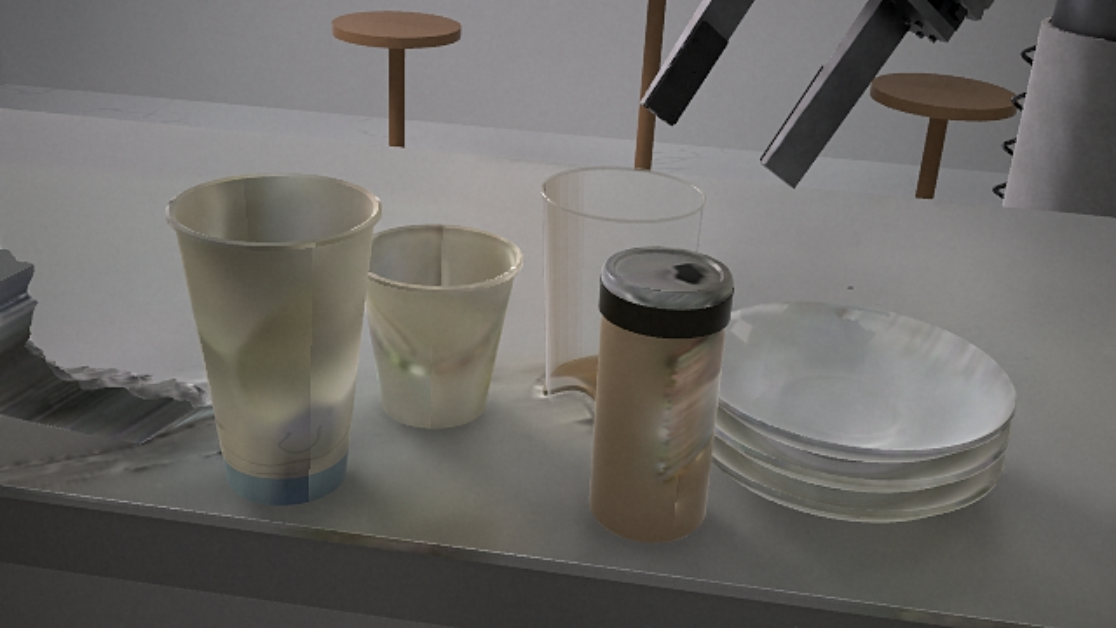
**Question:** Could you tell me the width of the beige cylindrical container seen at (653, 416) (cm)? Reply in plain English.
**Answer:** Around 5.3 cm across.

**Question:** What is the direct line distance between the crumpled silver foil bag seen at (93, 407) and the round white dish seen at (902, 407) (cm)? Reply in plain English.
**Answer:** 39.6 cm or so.

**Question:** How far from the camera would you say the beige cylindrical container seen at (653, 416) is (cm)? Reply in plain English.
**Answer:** Roughly 53.0 cm from the viewpoint.

